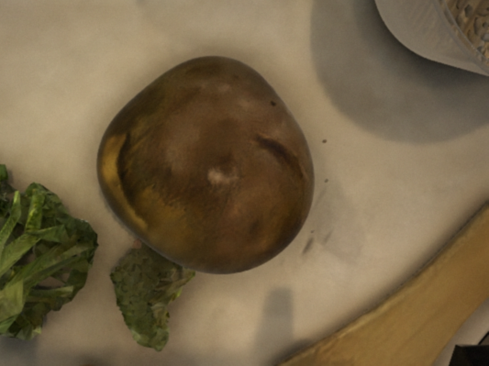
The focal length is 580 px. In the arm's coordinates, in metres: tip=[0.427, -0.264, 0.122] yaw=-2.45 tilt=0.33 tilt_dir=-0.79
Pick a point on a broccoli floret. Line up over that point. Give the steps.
Broccoli floret: pixel (2, 293)
Going straight down, the gripper lands at: (211, 253)
Error right in the image ≈ -0.059 m
Error up in the image ≈ -0.016 m
Image right, in the arm's axes = (cos(yaw), sin(yaw)) = (cos(-2.45), sin(-2.45)) = (-0.770, -0.638)
Image up, in the arm's axes = (-sin(yaw), cos(yaw)) = (0.638, -0.770)
Move = error right * image right + error up * image up = -0.059 * (-0.770, -0.638) + (-0.016) * (0.638, -0.770) = (0.035, 0.050) m
New position = tip + move = (0.427, -0.264) + (0.035, 0.050) = (0.462, -0.214) m
Length of the move = sqrt(0.035^2 + 0.050^2) = 0.061 m
Lined up already (within 0.02 m)? 0.061 >= 0.02, so no
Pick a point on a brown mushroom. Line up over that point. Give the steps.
Brown mushroom: pixel (181, 171)
Going straight down, the gripper lands at: (211, 253)
Error right in the image ≈ -0.008 m
Error up in the image ≈ 0.021 m
Image right, in the arm's axes = (cos(yaw), sin(yaw)) = (cos(-2.45), sin(-2.45)) = (-0.770, -0.638)
Image up, in the arm's axes = (-sin(yaw), cos(yaw)) = (0.638, -0.770)
Move = error right * image right + error up * image up = -0.008 * (-0.770, -0.638) + 0.021 * (0.638, -0.770) = (0.020, -0.011) m
New position = tip + move = (0.427, -0.264) + (0.020, -0.011) = (0.447, -0.275) m
Length of the move = sqrt(0.020^2 + (-0.011)^2) = 0.023 m
Lined up already (within 0.02 m)? 0.023 >= 0.02, so no
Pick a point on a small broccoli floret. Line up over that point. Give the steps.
Small broccoli floret: pixel (138, 288)
Going straight down, the gripper lands at: (211, 253)
Error right in the image ≈ -0.022 m
Error up in the image ≈ -0.018 m
Image right, in the arm's axes = (cos(yaw), sin(yaw)) = (cos(-2.45), sin(-2.45)) = (-0.770, -0.638)
Image up, in the arm's axes = (-sin(yaw), cos(yaw)) = (0.638, -0.770)
Move = error right * image right + error up * image up = -0.022 * (-0.770, -0.638) + (-0.018) * (0.638, -0.770) = (0.005, 0.028) m
New position = tip + move = (0.427, -0.264) + (0.005, 0.028) = (0.432, -0.236) m
Length of the move = sqrt(0.005^2 + 0.028^2) = 0.028 m
Lined up already (within 0.02 m)? 0.028 >= 0.02, so no
